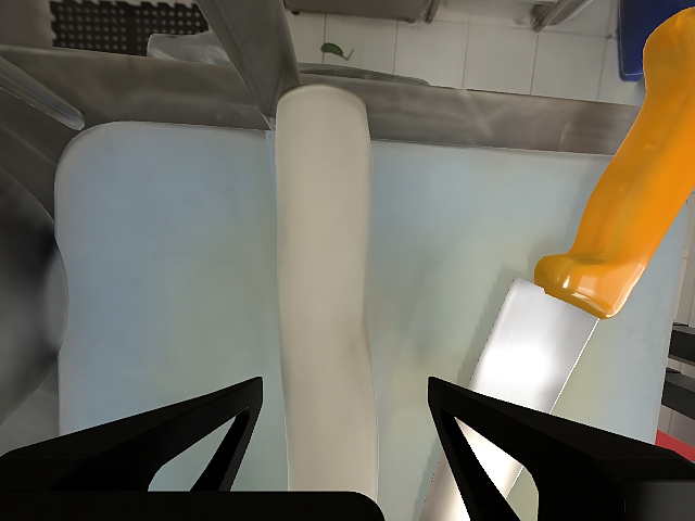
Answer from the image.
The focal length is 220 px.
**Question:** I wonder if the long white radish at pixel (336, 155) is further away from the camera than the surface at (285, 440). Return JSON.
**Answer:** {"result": false}

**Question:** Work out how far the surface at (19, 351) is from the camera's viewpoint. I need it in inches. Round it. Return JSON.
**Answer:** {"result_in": 4}

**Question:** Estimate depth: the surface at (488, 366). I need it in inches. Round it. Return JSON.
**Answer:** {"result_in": 5}

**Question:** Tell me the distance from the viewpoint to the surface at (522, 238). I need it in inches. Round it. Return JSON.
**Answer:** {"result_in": 5}

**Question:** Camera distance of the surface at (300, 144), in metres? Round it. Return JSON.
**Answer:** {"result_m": 0.07}

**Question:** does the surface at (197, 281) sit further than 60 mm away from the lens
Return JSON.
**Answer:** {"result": true}

